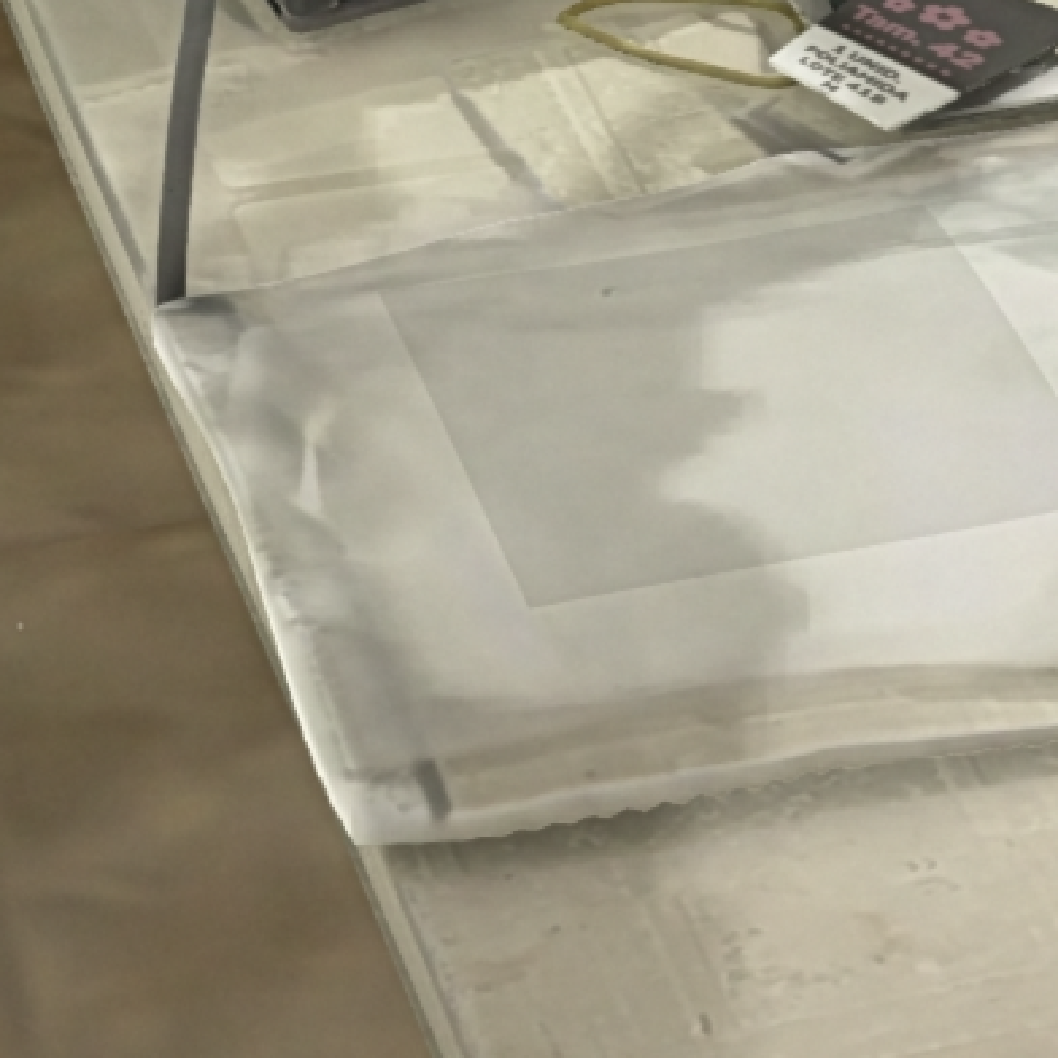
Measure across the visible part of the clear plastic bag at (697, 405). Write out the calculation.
Real size ≈ 11.9 cm
Edge pixels: (456, 450), (1025, 346)
Size in pixels = √((1025 - 456)² + (450 - 346)²) = 578 px
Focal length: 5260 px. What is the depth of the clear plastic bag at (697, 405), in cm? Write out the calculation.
Depth = focal length · real size / size in pixels = 5260 · 11.9 / 578 = 108.3 cm
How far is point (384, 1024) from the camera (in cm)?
208.6
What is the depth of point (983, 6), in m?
1.188
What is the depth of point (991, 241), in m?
1.116
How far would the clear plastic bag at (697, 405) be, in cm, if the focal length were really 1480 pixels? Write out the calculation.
Depth = focal length · real size / size in pixels = 1480 · 11.9 / 578 = 30.5 cm
